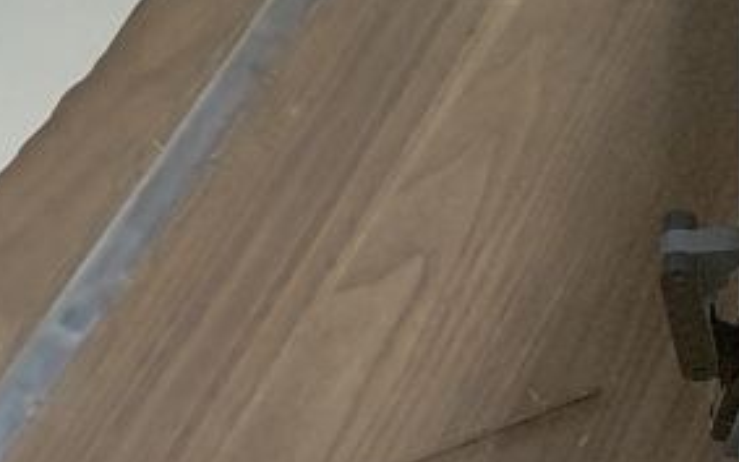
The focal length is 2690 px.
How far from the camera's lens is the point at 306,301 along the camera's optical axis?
1.029m

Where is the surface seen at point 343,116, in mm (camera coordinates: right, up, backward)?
(-11, 46, -1087)

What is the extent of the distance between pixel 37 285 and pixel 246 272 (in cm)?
8.0

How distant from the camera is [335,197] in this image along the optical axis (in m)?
1.061

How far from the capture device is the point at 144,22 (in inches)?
43.51

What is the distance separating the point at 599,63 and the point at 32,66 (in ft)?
0.767

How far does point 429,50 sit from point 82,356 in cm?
21.1

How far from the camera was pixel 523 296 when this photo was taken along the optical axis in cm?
104.2

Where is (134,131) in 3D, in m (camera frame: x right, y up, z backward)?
(-0.093, 0.039, -1.070)

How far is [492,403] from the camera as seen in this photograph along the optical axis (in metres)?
1.010

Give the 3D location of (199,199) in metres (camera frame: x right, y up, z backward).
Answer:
(-0.066, 0.012, -1.053)

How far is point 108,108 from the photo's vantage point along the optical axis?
1.075 metres

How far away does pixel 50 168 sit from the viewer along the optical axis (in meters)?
1.054

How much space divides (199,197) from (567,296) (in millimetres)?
149

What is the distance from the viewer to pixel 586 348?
1030 mm

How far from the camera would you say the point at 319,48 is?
110.7 cm
